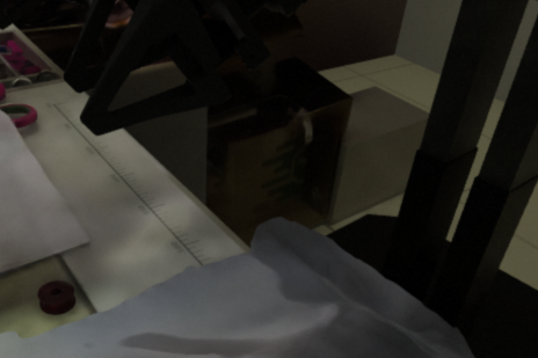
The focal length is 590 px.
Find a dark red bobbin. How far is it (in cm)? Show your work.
Position in the image: (60, 293)
Endpoints: (54, 280), (58, 315)
Apparent span = √((58 − 54)² + (315 − 280)²) = 35 px
Real span ≈ 2.2 cm
Distance = focal length × real span ÷ apparent span = 590 × 2.2 ÷ 35 = 37.1 cm
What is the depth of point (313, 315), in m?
0.315
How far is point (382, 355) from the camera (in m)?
0.277
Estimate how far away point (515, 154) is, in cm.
74.5
